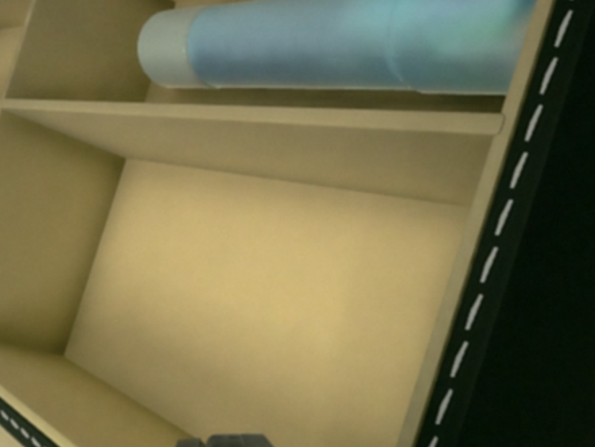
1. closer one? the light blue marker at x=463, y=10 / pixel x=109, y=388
light blue marker at x=463, y=10
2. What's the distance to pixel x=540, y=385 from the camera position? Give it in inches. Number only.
3.9
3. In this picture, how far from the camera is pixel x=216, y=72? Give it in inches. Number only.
7.7
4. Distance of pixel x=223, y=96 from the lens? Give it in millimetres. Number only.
218
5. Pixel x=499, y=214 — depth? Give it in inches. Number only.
3.8
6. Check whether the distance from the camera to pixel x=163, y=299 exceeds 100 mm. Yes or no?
yes
